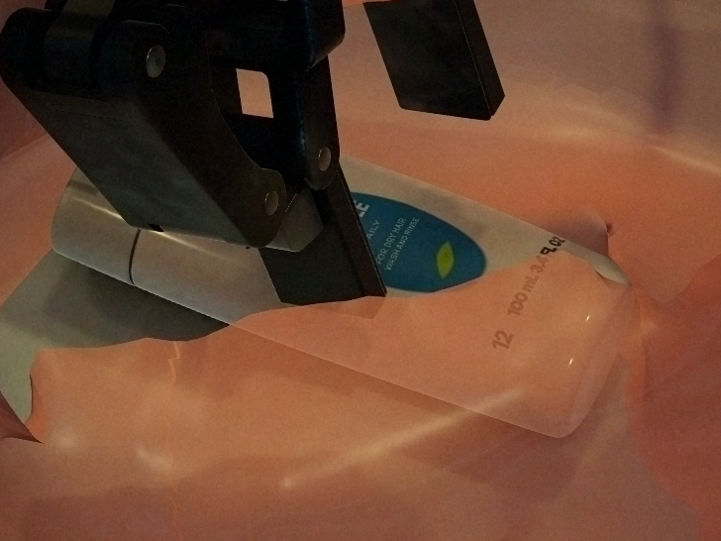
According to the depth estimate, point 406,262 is 60 centimeters from the camera.
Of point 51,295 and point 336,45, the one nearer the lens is point 336,45.
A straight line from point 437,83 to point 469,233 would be 3 centimeters long.
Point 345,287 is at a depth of 56 centimeters.
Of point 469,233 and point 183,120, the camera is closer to point 183,120.
